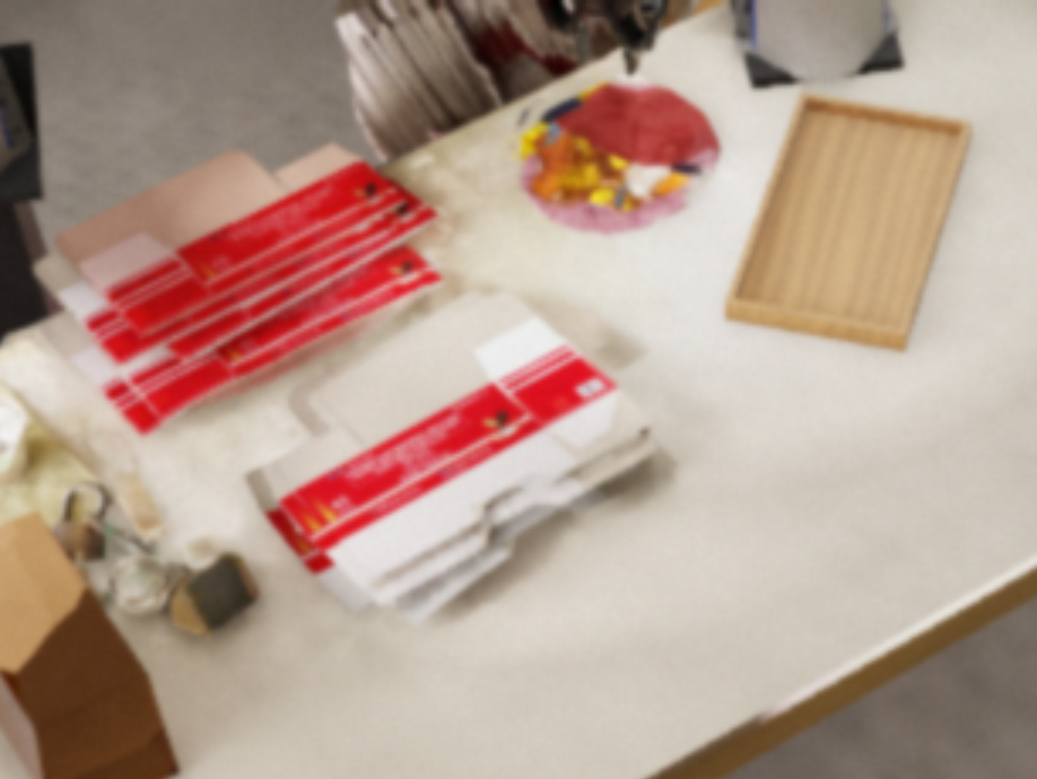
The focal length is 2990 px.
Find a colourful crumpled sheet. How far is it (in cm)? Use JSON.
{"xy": [652, 160], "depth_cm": 318.4}
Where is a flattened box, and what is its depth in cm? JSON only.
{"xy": [462, 408], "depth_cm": 293.9}
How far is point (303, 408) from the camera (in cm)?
299.1
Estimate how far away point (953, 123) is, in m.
3.212
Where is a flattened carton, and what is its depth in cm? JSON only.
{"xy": [272, 337], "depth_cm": 302.4}
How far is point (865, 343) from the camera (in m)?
3.058
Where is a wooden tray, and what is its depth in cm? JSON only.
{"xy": [828, 191], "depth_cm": 317.4}
